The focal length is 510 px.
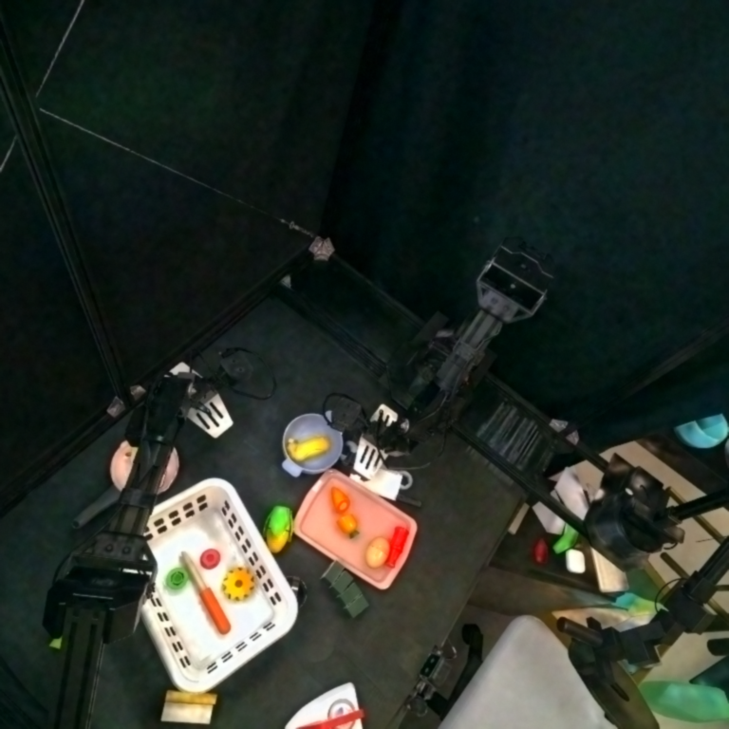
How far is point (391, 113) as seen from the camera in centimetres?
94.8

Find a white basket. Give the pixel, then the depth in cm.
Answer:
[198, 640], 84.0 cm

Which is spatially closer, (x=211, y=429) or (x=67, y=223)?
(x=67, y=223)

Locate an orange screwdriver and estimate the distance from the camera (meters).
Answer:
(211,603), 0.851 meters

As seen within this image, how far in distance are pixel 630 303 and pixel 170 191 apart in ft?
2.559

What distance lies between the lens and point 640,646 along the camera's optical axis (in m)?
0.812

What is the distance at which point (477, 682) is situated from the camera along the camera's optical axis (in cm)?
115.6

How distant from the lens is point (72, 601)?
553 millimetres

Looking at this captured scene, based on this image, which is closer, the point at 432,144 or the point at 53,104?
the point at 53,104

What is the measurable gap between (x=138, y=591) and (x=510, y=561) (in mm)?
892

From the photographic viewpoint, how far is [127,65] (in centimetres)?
53.1

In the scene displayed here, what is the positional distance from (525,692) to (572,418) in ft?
2.073

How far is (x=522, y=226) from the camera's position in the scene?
1.050 m

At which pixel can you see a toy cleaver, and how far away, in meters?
(391, 485), 1.044 meters

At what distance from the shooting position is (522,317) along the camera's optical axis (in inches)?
30.63

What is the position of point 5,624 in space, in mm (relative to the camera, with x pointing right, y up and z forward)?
(-557, -403, 792)

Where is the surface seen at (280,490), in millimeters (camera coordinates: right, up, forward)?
(-164, -245, 995)

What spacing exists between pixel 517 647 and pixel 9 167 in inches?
51.89

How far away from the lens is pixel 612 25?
677 mm

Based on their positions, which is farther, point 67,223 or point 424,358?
point 424,358

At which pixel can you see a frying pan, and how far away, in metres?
(117, 475), 0.926 metres
